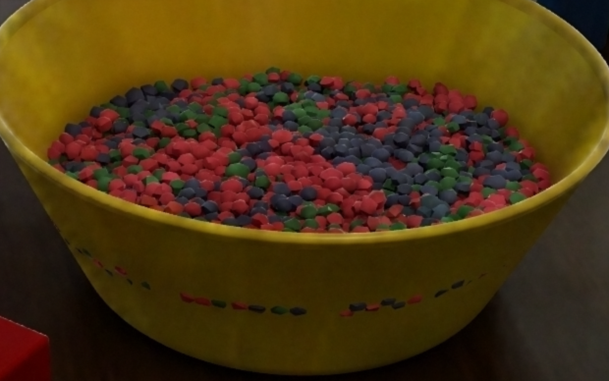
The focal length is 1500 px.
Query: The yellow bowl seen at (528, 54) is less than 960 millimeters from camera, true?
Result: Yep
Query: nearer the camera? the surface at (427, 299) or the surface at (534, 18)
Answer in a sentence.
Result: I'd say the surface at (427, 299).
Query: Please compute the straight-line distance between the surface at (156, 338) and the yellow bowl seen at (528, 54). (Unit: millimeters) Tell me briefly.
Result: Just about 146 millimeters.
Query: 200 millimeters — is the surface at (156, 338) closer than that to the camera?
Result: Nope
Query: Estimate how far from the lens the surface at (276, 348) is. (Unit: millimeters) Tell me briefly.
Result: 382 millimeters, roughly.
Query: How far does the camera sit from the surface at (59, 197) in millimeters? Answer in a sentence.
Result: Its depth is about 368 millimeters.
